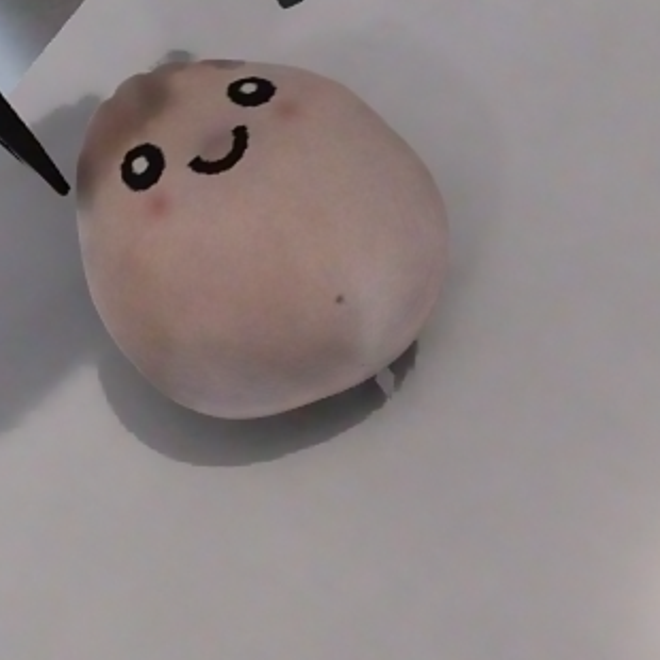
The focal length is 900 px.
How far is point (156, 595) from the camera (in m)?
0.24
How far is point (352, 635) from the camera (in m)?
0.22
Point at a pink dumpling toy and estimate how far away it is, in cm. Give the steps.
Position in the image: (235, 199)
Endpoints: (78, 239), (448, 239)
Size in the image = 448 - 78 = 370 px
True size ≈ 8.7 cm
Depth = focal length · true size / size in the image = 900 · 8.7 / 370 = 21.2 cm
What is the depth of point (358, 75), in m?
0.29
